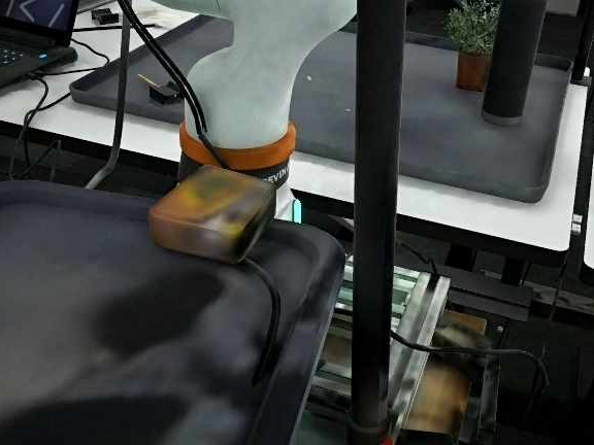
Work out how far the spot at pixel <10, 174> is from the camera's viewpoint. Give it in centimeters.
=> 106.2 centimetres.
Tell me the distance from the camera to the small yellowish-brown box near <218, 195>. Give it in centimeters.
=> 60.3 centimetres.
what is distance of the black bottle near <520, 43> to the camera
Give it in centimeters.
=> 116.3 centimetres.
camera distance: the spot at pixel <136, 36> less than the spot at pixel <198, 394>? (Y/N)
=> N.
closer one? the spot at pixel <57, 245> / the spot at pixel <557, 130>
=> The spot at pixel <57, 245>.
